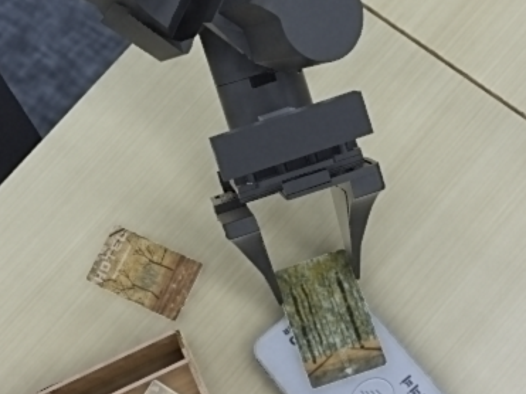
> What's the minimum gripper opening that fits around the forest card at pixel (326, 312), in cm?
5.4 cm
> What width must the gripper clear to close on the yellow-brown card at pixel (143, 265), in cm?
4.6 cm
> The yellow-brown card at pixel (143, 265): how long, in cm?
7.3 cm
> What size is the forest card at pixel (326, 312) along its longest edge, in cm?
8.6 cm
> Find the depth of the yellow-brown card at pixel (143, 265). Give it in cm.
93.7 cm
